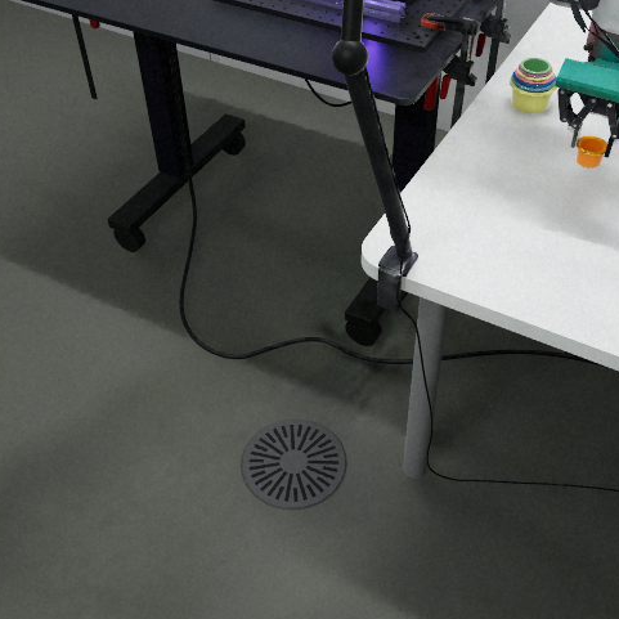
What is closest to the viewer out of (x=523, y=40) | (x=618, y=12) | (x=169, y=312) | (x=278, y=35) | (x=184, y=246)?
(x=618, y=12)

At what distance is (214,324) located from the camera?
200.6 centimetres

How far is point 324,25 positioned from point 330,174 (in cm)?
87.9

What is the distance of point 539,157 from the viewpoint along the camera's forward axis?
1.42 meters

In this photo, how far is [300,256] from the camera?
2.16 meters

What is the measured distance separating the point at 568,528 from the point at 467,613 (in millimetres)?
268

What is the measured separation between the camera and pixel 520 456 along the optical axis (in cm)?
173.5

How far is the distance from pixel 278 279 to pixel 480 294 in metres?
0.96

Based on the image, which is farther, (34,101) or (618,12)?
(34,101)

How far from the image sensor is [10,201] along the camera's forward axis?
92.28 inches

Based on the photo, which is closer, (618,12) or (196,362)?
(618,12)

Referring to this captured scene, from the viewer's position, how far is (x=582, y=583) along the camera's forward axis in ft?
5.08

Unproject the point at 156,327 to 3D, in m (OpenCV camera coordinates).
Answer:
(-0.364, 0.042, 2.004)

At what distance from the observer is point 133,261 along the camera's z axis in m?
2.16

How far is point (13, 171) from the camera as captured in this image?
7.998 ft

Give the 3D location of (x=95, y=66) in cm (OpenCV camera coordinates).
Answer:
(-72.6, -82.6, 283.5)

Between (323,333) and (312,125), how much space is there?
0.86 metres
